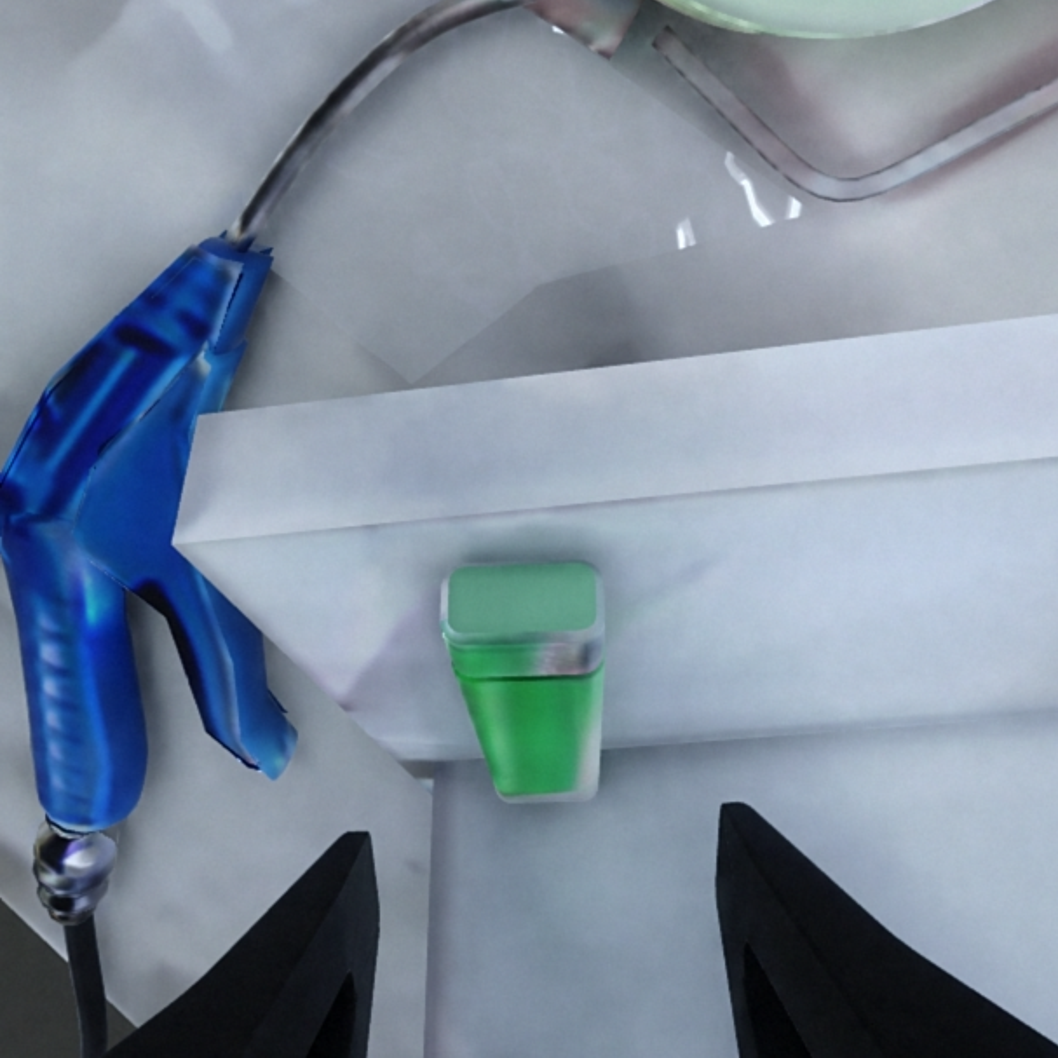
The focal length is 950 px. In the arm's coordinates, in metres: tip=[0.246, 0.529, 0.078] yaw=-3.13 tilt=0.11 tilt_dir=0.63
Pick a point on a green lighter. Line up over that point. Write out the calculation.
Green lighter: pixel (520, 661)
Going straight down, the gripper lands at: (559, 711)
Error right in the image: about -0.004 m
Error up in the image: about 0.017 m
Image right, in the arm's axes = (cos(yaw), sin(yaw)) = (cos(-3.13), sin(-3.13)) = (-1.000, -0.012)
Image up, in the arm's axes = (-sin(yaw), cos(yaw)) = (0.012, -1.000)
Move = error right * image right + error up * image up = -0.004 * (-1.000, -0.012) + 0.017 * (0.012, -1.000) = (0.004, -0.017) m
Goal = tip + move = (0.246, 0.529) + (0.004, -0.017) = (0.250, 0.512) m
Length of the move = sqrt(0.004^2 + (-0.017)^2) = 0.017 m
Lined up already (within 0.02 m)? 0.017 < 0.02, so yes
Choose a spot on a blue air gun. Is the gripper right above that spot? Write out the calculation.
Blue air gun: pixel (89, 732)
Going straight down, the gripper lands at: (559, 711)
Error right in the image: about -0.135 m
Error up in the image: about -0.083 m
Image right, in the arm's axes = (cos(yaw), sin(yaw)) = (cos(-3.13), sin(-3.13)) = (-1.000, -0.012)
Image up, in the arm's axes = (-sin(yaw), cos(yaw)) = (0.012, -1.000)
Move = error right * image right + error up * image up = -0.135 * (-1.000, -0.012) + (-0.083) * (0.012, -1.000) = (0.134, 0.085) m
Goal = tip + move = (0.246, 0.529) + (0.134, 0.085) = (0.380, 0.614) m
Length of the move = sqrt(0.134^2 + 0.085^2) = 0.159 m
Lined up (within 0.02 m)? 0.159 >= 0.02, so no
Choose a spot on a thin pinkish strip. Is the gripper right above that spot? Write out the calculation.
Thin pinkish strip: pixel (999, 124)
Going straight down, the gripper lands at: (559, 711)
Error right in the image: about 0.085 m
Error up in the image: about 0.067 m
Image right, in the arm's axes = (cos(yaw), sin(yaw)) = (cos(-3.13), sin(-3.13)) = (-1.000, -0.012)
Image up, in the arm's axes = (-sin(yaw), cos(yaw)) = (0.012, -1.000)
Move = error right * image right + error up * image up = 0.085 * (-1.000, -0.012) + 0.067 * (0.012, -1.000) = (-0.084, -0.068) m
Goal = tip + move = (0.246, 0.529) + (-0.084, -0.068) = (0.162, 0.461) m
Length of the move = sqrt((-0.084)^2 + (-0.068)^2) = 0.108 m
Lined up (within 0.02 m)? 0.108 >= 0.02, so no
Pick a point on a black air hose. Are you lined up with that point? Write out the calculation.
Black air hose: pixel (86, 973)
Going straight down, the gripper lands at: (559, 711)
Error right in the image: about -0.171 m
Error up in the image: about -0.200 m
Image right, in the arm's axes = (cos(yaw), sin(yaw)) = (cos(-3.13), sin(-3.13)) = (-1.000, -0.012)
Image up, in the arm's axes = (-sin(yaw), cos(yaw)) = (0.012, -1.000)
Move = error right * image right + error up * image up = -0.171 * (-1.000, -0.012) + (-0.200) * (0.012, -1.000) = (0.169, 0.202) m
Goal = tip + move = (0.246, 0.529) + (0.169, 0.202) = (0.415, 0.731) m
Length of the move = sqrt(0.169^2 + 0.202^2) = 0.263 m
Lined up (within 0.02 m)? 0.263 >= 0.02, so no
